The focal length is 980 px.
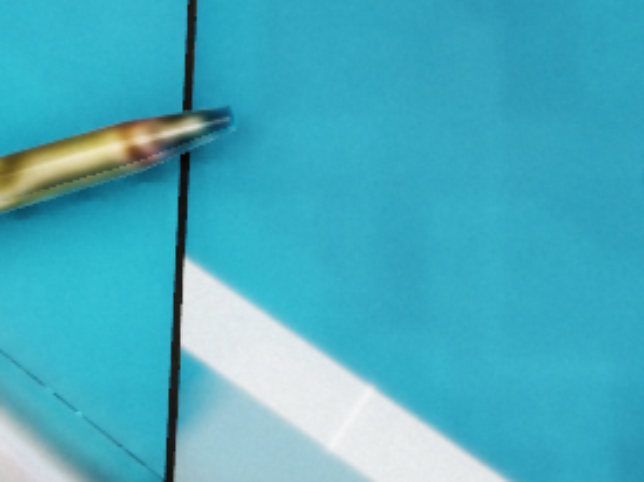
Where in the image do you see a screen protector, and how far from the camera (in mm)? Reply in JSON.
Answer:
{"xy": [352, 452], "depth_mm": 118}

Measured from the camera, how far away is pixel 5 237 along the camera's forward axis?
5.14 inches

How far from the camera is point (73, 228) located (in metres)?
0.129

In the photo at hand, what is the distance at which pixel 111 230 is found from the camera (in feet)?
0.421

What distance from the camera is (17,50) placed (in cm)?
13.3

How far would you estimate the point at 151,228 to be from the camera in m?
0.127

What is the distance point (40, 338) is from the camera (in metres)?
0.128

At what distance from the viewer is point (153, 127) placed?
0.121 m
